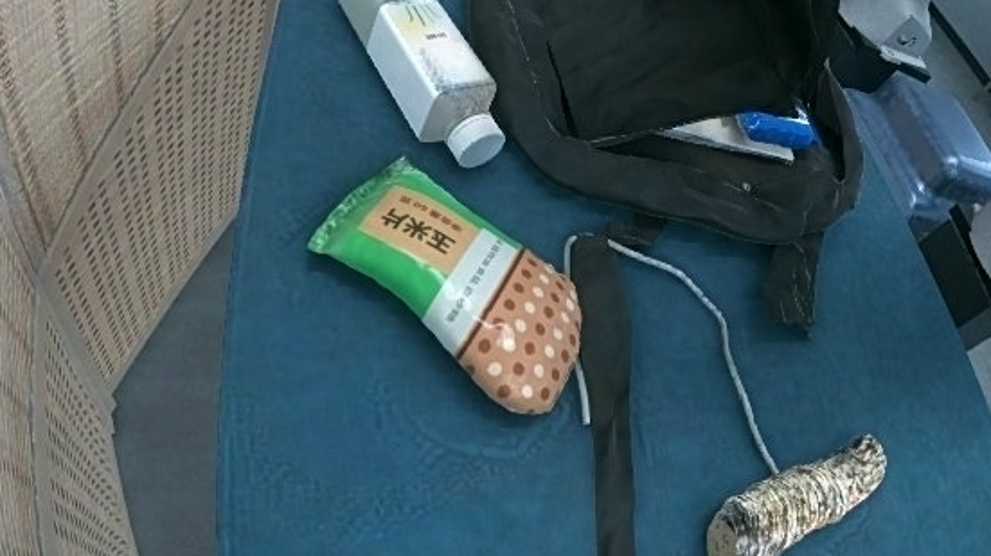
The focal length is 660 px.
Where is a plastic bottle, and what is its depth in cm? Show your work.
Location: (401, 15)
Endpoints: (375, 67), (448, 16)
Size in pixels = √((448 - 375)² + (67 - 16)²) = 89 px
Actual size ≈ 6.8 cm
Depth = focal length × actual size / size in pixels = 660 × 6.8 / 89 = 50.4 cm
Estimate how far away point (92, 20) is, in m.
0.45
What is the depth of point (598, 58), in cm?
56.0
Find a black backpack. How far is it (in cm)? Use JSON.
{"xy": [583, 53], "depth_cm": 56.5}
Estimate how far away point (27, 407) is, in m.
0.39
